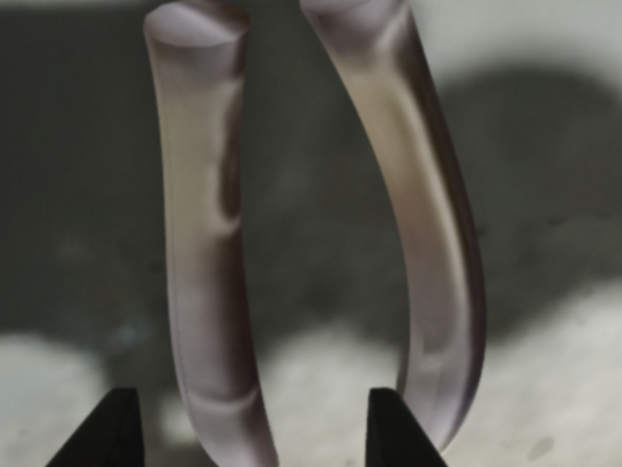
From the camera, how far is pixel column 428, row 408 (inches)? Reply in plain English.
It's 9.4 in away.
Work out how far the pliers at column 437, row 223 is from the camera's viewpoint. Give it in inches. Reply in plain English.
Looks like 8.2 in.
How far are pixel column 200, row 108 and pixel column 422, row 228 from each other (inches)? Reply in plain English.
About 2.0 in apart.
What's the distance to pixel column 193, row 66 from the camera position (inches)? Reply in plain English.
Maybe 7.0 in.
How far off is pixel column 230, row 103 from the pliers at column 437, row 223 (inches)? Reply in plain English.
Just about 1.9 in.
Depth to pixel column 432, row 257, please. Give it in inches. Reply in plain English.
I'd say 8.4 in.
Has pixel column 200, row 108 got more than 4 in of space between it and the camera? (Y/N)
Y
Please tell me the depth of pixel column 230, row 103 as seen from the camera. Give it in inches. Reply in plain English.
Roughly 7.2 in.
